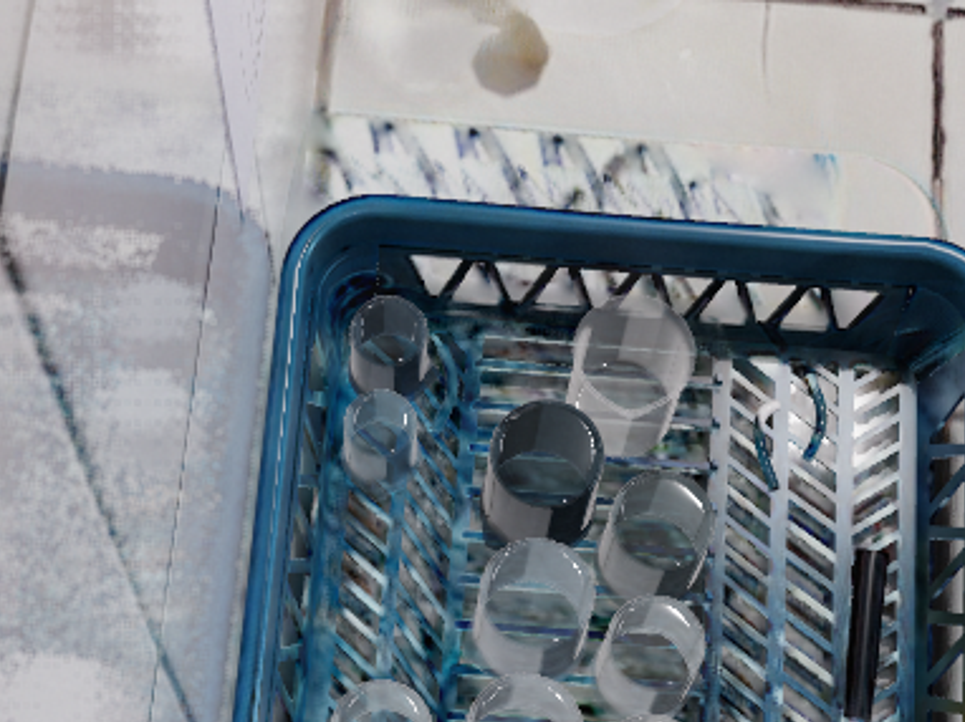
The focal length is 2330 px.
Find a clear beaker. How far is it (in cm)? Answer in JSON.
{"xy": [367, 458], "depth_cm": 95.1}
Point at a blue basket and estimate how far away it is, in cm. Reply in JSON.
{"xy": [943, 294], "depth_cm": 97.7}
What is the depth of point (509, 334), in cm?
101.6
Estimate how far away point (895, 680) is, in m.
0.975
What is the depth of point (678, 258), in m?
0.972
